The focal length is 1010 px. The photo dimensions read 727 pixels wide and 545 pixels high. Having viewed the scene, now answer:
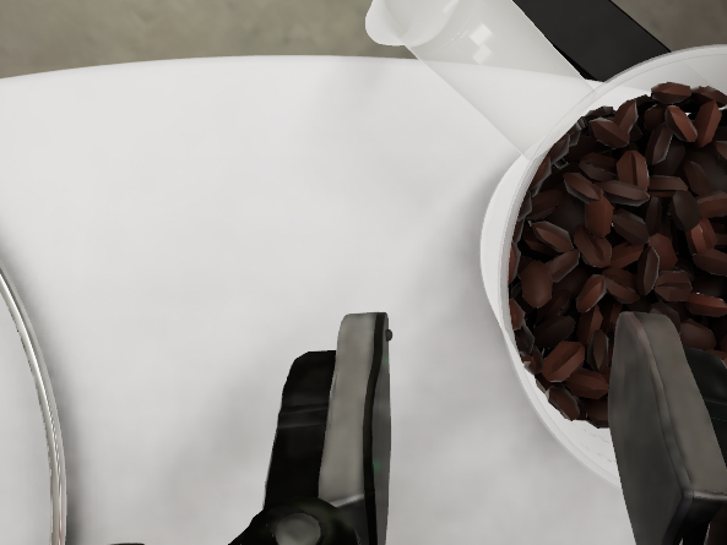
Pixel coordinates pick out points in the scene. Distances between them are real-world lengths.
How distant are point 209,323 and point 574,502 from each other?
0.105 m

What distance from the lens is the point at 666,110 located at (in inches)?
7.56

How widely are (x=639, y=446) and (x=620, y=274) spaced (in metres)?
0.070

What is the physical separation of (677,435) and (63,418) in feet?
0.595

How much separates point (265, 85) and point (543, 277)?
0.314 feet

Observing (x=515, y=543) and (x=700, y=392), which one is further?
(x=515, y=543)

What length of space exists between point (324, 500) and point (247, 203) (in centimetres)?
15.0

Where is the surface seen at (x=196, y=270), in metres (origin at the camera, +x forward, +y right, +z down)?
(0.255, -0.041, -0.001)

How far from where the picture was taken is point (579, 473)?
0.854 ft

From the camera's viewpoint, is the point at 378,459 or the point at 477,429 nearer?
the point at 378,459

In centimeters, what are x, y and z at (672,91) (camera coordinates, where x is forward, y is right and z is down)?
(19.0, 5.9, -3.5)

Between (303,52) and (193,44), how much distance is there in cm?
10.0

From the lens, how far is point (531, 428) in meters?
0.259

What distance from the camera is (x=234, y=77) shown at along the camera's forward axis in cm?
25.1

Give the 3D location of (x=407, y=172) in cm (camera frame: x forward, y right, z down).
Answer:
(25.3, 1.1, -2.5)

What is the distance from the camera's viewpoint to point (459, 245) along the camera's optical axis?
0.836 ft

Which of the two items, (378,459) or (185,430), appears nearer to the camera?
(378,459)

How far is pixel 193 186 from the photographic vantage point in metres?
0.253

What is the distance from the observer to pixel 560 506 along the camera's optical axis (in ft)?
0.857

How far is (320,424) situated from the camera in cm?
12.6

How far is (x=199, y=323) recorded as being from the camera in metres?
0.256
